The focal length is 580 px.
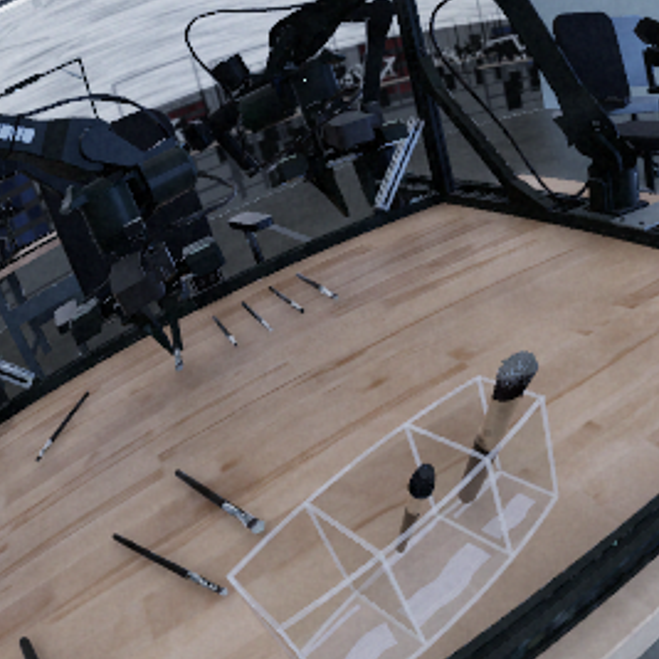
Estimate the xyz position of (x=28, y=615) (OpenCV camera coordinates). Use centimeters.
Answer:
(-25.8, 20.8, 39.3)

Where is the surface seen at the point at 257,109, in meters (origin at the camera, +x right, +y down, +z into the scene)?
(-0.107, -0.290, 0.746)

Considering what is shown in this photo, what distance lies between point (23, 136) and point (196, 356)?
33.6 cm

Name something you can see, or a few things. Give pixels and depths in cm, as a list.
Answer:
- thick makeup brush (502, 408): 24.9 cm
- clear plastic brush organizer (344, 630): 22.6 cm

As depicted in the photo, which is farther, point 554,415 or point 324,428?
point 324,428

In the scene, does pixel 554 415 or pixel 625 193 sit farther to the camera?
pixel 625 193

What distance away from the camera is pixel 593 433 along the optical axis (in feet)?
1.17

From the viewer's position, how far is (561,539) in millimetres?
288

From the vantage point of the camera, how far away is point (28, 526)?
510 millimetres

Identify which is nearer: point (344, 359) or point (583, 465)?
point (583, 465)

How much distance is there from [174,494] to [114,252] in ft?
0.87

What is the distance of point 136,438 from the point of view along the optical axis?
1.910 ft

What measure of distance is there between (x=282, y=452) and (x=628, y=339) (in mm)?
303

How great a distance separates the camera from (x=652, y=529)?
24.6cm

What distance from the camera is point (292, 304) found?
74.3 centimetres

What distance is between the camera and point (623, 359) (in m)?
0.42

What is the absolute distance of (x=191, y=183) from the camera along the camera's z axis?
65.0 centimetres

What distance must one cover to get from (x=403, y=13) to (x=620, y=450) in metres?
0.80
